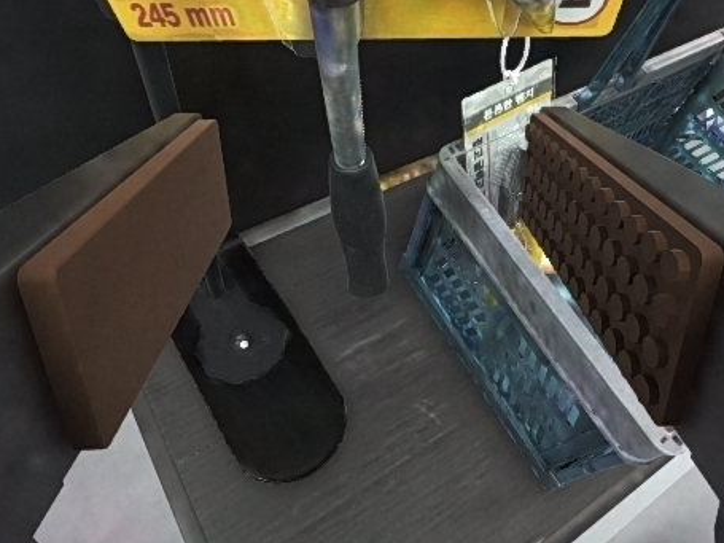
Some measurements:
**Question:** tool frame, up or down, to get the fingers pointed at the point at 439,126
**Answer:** down

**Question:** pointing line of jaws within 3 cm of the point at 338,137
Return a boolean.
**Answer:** True

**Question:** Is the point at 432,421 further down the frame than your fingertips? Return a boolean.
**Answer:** True

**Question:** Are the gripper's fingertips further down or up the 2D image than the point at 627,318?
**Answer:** Up

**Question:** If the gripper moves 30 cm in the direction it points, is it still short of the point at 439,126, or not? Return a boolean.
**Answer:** True

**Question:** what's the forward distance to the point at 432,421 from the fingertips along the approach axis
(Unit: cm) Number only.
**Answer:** 19.7

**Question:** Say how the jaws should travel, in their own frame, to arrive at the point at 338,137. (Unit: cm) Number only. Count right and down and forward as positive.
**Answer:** (-1.1, 1.5, 7.4)

